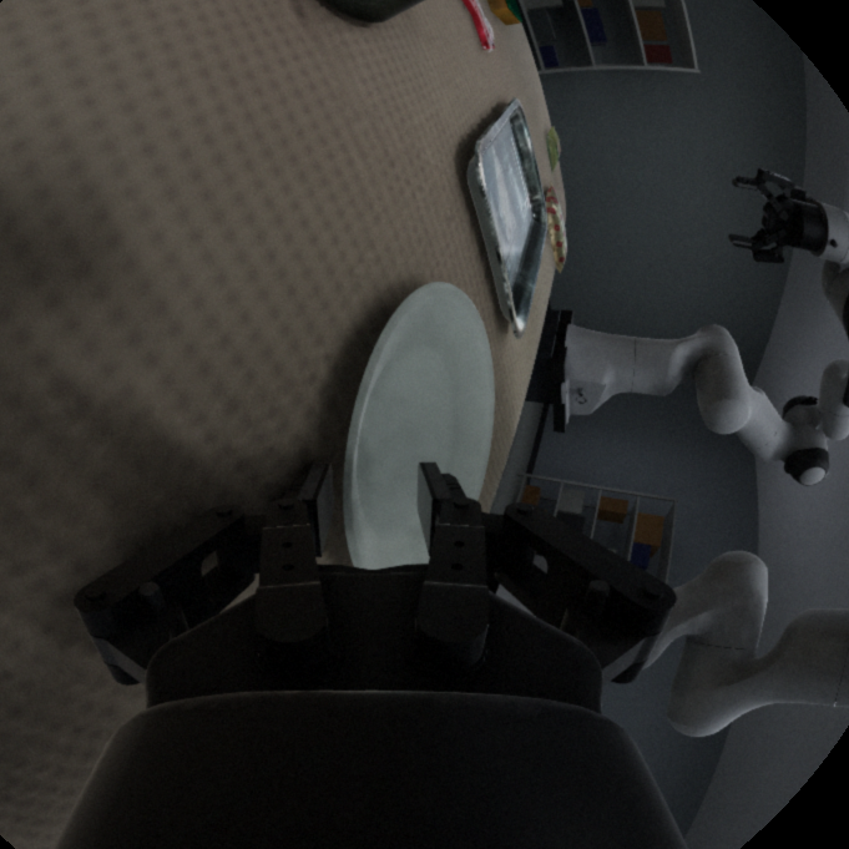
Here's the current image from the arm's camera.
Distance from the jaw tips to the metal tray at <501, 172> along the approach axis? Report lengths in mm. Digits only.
232

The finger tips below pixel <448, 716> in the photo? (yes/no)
no

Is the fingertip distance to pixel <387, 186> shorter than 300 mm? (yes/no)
yes

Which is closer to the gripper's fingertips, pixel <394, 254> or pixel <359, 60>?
pixel <394, 254>

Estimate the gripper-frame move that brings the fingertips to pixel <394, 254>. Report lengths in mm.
right 10, up 101, forward 61

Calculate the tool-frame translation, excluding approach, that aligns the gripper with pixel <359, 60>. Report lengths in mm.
left 8, up 209

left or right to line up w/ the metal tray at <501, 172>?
right

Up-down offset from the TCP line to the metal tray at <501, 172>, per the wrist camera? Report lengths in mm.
up 228

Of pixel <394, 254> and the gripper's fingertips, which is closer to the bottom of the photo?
the gripper's fingertips

